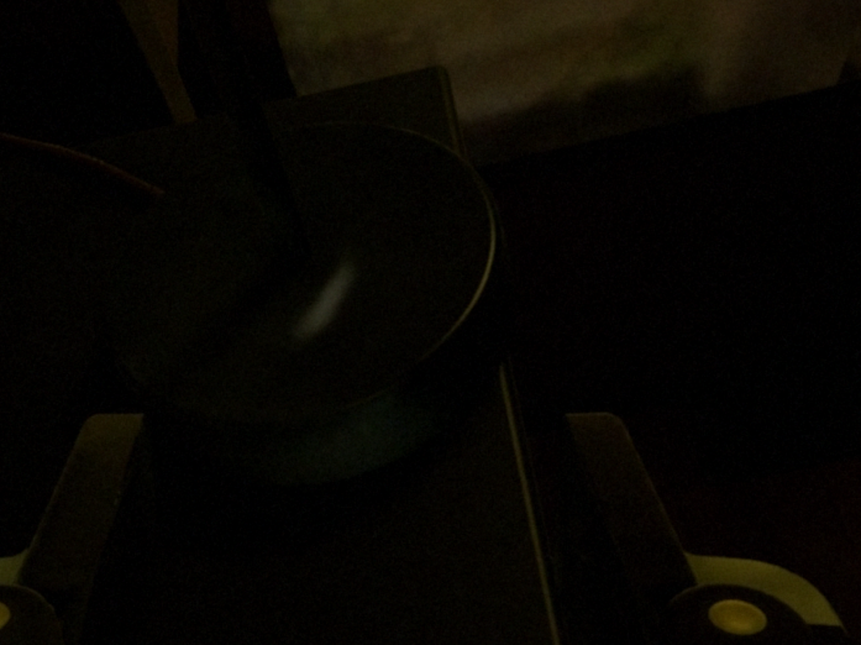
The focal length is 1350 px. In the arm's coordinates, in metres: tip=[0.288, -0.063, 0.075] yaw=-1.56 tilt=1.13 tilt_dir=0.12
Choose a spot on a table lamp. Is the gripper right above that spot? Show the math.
Table lamp: pixel (382, 257)
Going straight down, the gripper lands: below the picture
Gap right in the picture: about -0.023 m
Gap up in the picture: about 0.172 m
Picture right, in the arm's axes = (cos(yaw), sin(yaw)) = (cos(-1.56), sin(-1.56)) = (0.011, -1.000)
Picture up, in the arm's axes = (-sin(yaw), cos(yaw)) = (1.000, 0.011)
Move = gap right * picture right + gap up * picture up = -0.023 * (0.011, -1.000) + 0.172 * (1.000, 0.011) = (0.172, 0.025) m
Goal = tip + move = (0.288, -0.063) + (0.172, 0.025) = (0.460, -0.038) m
Distance to move = sqrt(0.172^2 + 0.025^2) = 0.174 m
Lined up (within 0.02 m)? 0.174 >= 0.02, so no
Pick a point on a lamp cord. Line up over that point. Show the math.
Lamp cord: pixel (84, 161)
Going straight down, the gripper lands: below the picture
Gap right in the picture: about -0.134 m
Gap up in the picture: about 0.266 m
Picture right, in the arm's axes = (cos(yaw), sin(yaw)) = (cos(-1.56), sin(-1.56)) = (0.011, -1.000)
Picture up, in the arm's axes = (-sin(yaw), cos(yaw)) = (1.000, 0.011)
Move = gap right * picture right + gap up * picture up = -0.134 * (0.011, -1.000) + 0.266 * (1.000, 0.011) = (0.265, 0.137) m
Goal = tip + move = (0.288, -0.063) + (0.265, 0.137) = (0.553, 0.074) m
Distance to move = sqrt(0.265^2 + 0.137^2) = 0.298 m
Already lined up (within 0.02 m)? 0.298 >= 0.02, so no
